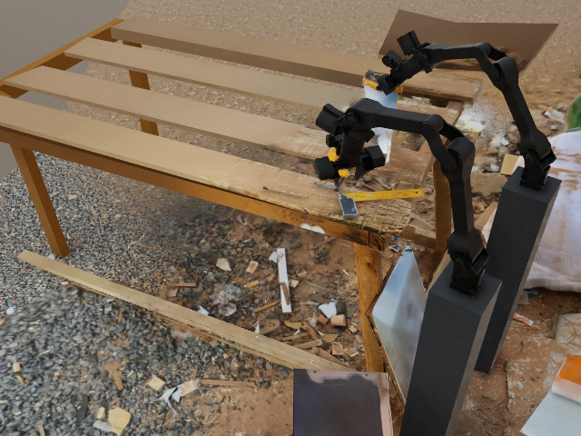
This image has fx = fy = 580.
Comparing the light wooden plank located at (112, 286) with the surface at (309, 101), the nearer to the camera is the surface at (309, 101).
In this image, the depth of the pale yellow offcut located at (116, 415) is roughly 2.21 m.
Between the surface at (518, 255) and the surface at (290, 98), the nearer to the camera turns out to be the surface at (518, 255).
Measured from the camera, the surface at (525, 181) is 1.78 m away.
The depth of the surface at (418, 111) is 2.14 m.
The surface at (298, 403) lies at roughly 1.58 m from the camera.
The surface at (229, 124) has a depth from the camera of 2.10 m.
